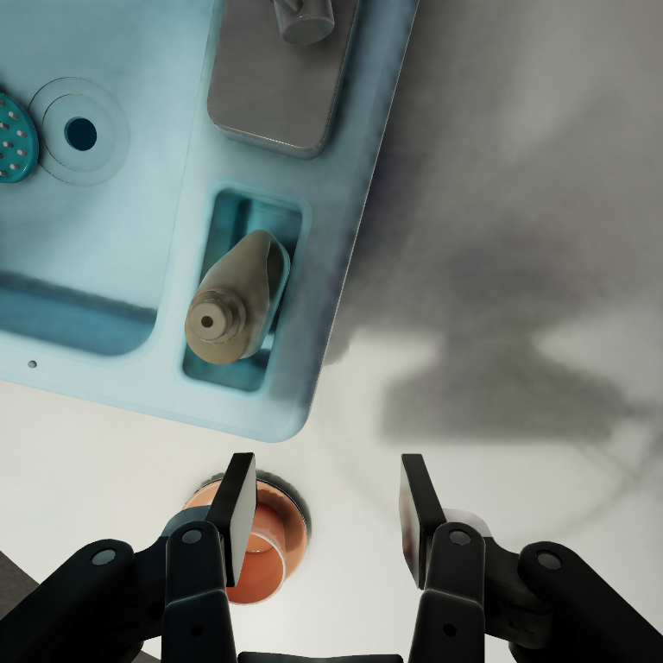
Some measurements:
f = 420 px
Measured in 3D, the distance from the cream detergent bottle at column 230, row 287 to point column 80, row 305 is 0.144 meters.
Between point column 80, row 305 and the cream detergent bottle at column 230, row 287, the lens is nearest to the cream detergent bottle at column 230, row 287.
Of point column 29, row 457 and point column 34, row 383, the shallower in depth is point column 34, row 383.
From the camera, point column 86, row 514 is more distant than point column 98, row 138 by 0.091 meters.
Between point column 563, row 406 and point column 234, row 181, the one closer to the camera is point column 234, row 181.
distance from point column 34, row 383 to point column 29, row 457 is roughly 0.162 meters
